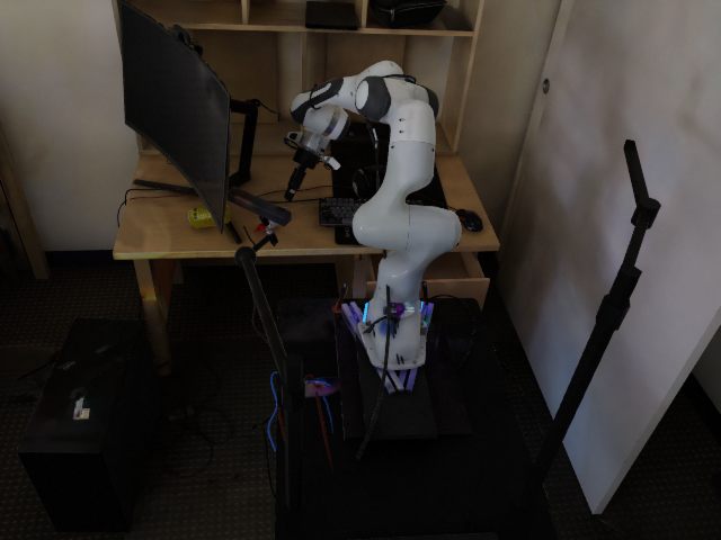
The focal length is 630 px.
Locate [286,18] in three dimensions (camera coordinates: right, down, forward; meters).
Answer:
(-0.254, -0.866, 2.172)

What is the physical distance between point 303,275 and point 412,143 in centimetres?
169.1

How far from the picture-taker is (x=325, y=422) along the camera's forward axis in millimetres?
1529

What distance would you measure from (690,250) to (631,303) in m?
0.317

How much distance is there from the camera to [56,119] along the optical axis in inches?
99.16

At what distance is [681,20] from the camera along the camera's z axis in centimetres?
165.5

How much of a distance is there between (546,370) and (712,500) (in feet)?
2.362

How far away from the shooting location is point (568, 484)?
89.83 inches

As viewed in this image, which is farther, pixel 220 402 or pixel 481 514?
pixel 220 402

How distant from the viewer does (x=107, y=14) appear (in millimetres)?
2283

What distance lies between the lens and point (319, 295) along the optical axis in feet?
9.688

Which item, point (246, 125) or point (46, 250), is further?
point (46, 250)

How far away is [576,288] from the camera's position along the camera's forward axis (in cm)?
226.6

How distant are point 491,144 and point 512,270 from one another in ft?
1.896

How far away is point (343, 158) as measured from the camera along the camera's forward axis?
2427 mm

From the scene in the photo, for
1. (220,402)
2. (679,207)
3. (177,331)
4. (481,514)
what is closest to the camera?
(481,514)

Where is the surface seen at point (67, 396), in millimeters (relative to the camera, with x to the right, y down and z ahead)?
(-868, 375, 1868)
